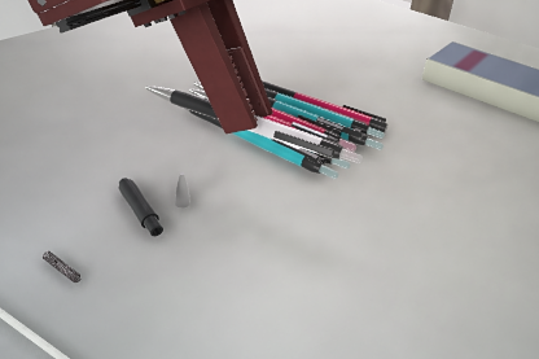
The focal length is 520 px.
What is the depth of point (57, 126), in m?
0.352
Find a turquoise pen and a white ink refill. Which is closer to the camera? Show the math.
Turquoise pen: at (289, 109), depth ≈ 39.4 cm
White ink refill: at (0, 311), depth ≈ 22.2 cm
Comparison: 22.2 < 39.4
Closer: white ink refill
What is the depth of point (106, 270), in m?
0.253
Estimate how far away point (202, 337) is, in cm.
22.8
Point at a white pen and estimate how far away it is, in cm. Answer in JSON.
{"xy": [266, 130], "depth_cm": 30.2}
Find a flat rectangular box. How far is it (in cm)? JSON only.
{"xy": [531, 96], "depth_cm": 44.4}
